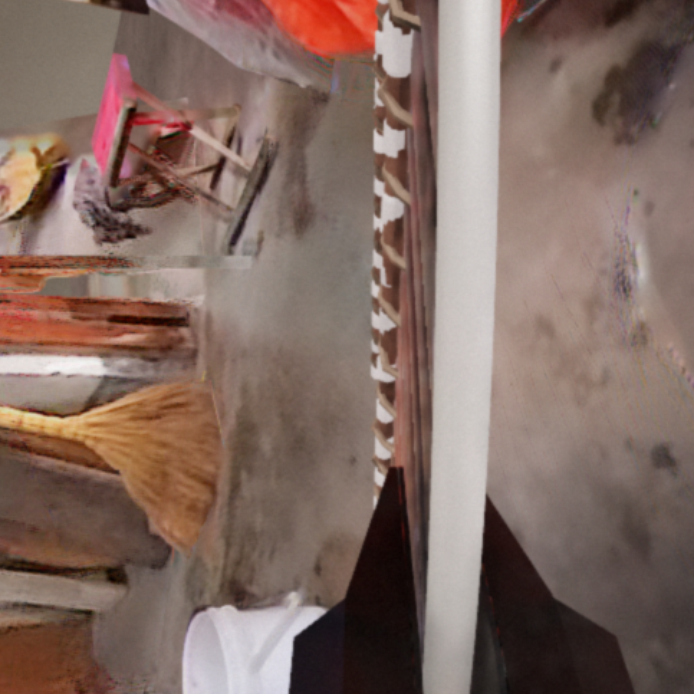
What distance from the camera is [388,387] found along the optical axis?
0.186m

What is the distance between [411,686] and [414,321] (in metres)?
0.060

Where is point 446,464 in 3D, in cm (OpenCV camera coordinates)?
(0.9, 1.0, 7.1)

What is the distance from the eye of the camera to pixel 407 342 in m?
0.140

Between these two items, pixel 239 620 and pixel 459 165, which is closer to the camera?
pixel 459 165

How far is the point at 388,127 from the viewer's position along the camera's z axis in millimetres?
130

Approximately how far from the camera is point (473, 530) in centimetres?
7.3

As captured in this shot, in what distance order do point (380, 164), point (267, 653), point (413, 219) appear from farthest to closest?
1. point (267, 653)
2. point (380, 164)
3. point (413, 219)

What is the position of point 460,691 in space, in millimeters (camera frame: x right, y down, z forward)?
(12, 36, 82)

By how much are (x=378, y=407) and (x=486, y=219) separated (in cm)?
13.1

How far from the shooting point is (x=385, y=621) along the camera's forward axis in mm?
77

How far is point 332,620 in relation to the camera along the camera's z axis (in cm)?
7.8

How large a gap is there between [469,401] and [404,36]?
70 mm

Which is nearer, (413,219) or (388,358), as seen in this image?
(413,219)

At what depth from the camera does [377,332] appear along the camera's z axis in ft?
0.997

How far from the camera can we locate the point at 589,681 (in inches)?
2.80

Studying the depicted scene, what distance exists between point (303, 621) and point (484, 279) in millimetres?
1302

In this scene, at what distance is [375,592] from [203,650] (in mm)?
1387

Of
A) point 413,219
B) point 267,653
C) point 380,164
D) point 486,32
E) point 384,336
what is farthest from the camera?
point 267,653

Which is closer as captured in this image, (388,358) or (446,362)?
(446,362)

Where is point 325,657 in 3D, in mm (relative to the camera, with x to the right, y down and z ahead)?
(-2, 29, 74)

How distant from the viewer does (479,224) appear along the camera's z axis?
6.5cm
